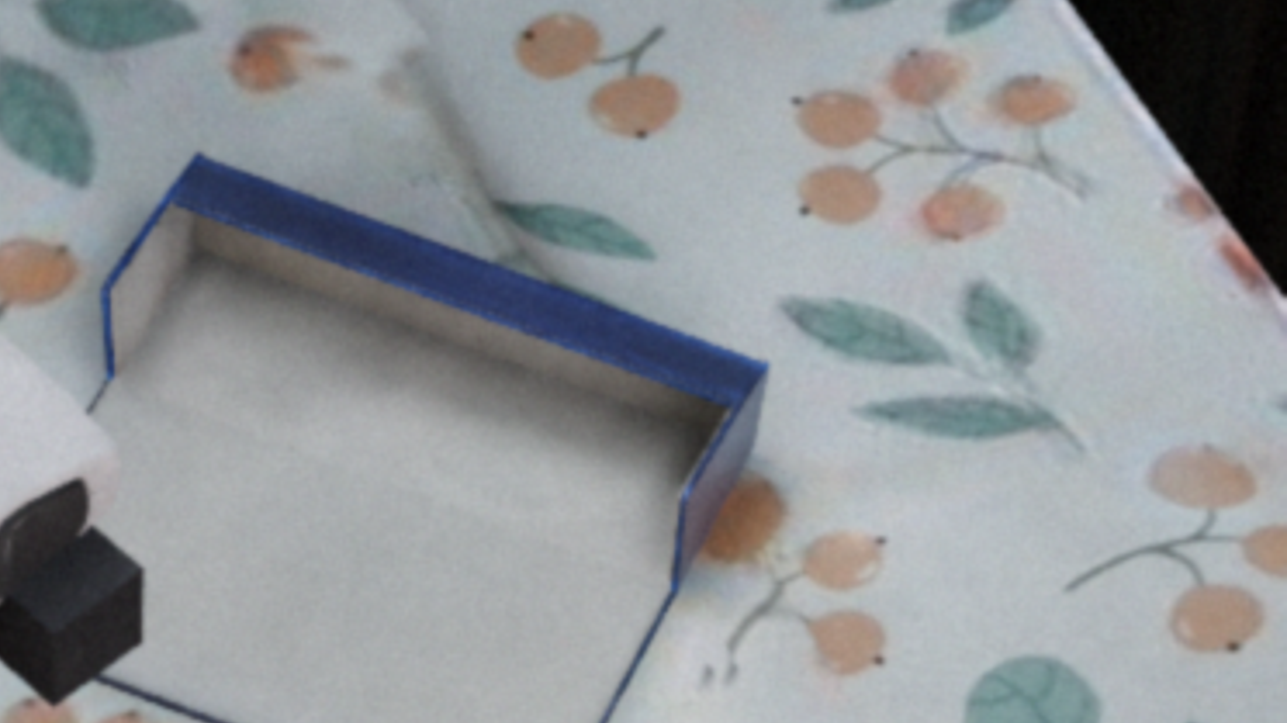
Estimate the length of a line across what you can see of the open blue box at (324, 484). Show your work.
Physical span ≈ 15.9 cm
Endpoints: (94, 400), (667, 611)
Apparent span = √((667 − 94)² + (611 − 400)²) = 611 px
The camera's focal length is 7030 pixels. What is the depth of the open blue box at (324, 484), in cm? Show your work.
Distance = focal length × physical span / apparent span = 7030 × 15.9 / 611 = 182.9 cm
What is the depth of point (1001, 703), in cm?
174.9
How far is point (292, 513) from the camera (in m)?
1.78
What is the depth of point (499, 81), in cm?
188.0
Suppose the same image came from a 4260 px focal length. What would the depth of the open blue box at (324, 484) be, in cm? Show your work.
Distance = focal length × physical span / apparent span = 4260 × 15.9 / 611 = 110.9 cm
